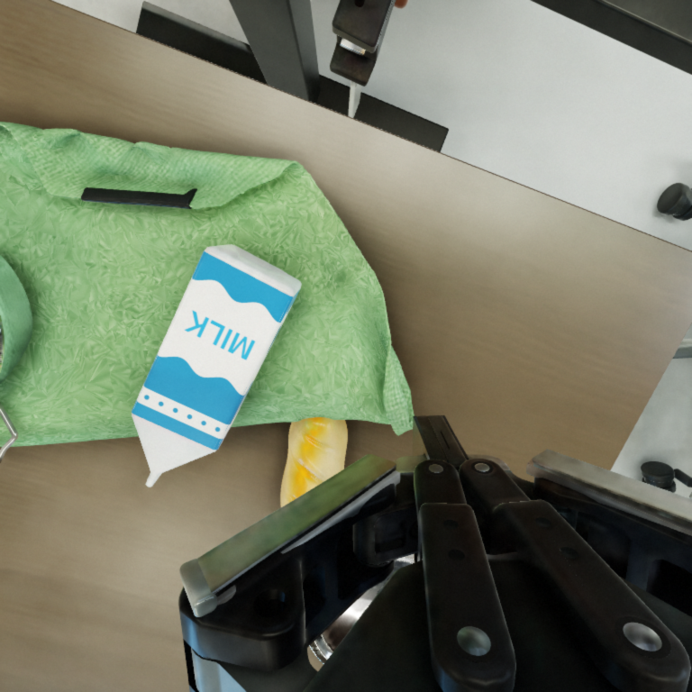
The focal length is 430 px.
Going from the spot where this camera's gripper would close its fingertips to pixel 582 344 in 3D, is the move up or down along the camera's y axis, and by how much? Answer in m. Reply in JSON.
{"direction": "up", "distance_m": 0.036}

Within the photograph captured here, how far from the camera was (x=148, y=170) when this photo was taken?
196mm

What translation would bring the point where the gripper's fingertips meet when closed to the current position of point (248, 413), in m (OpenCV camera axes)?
(-0.077, -0.003, 0.037)

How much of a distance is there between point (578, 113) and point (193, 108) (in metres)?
0.920

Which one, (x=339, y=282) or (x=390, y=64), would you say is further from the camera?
(x=390, y=64)

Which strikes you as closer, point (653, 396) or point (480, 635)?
point (480, 635)

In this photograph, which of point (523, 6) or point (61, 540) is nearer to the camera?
point (61, 540)

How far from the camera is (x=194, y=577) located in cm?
7.8

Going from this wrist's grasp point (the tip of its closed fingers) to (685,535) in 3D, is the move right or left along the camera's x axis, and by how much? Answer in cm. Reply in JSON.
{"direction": "right", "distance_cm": 4.1}

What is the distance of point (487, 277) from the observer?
0.213 meters

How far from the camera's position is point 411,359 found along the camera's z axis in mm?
223

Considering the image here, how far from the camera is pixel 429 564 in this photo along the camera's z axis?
8.0 cm

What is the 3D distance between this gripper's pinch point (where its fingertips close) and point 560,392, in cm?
10.4

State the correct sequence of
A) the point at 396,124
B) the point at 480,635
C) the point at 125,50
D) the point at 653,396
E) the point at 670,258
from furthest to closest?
the point at 653,396 > the point at 396,124 > the point at 670,258 > the point at 125,50 > the point at 480,635

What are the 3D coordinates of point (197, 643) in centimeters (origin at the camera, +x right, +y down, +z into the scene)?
(-2.6, 5.2, 7.5)

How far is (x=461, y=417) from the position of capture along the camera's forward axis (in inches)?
9.10

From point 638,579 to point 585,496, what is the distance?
0.020 meters

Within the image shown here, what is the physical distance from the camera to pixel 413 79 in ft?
2.742

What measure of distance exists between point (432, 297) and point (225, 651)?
0.172 meters

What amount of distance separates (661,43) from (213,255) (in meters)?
0.199

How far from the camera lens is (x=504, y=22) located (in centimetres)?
81.8

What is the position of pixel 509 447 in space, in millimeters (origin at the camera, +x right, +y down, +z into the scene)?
(89, 55, 236)

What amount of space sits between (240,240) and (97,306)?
72 millimetres

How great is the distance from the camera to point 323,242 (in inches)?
7.78

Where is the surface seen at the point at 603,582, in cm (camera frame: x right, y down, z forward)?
(4.4, 4.1, 7.5)

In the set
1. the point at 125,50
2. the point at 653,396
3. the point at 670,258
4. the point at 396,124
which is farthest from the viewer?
the point at 653,396
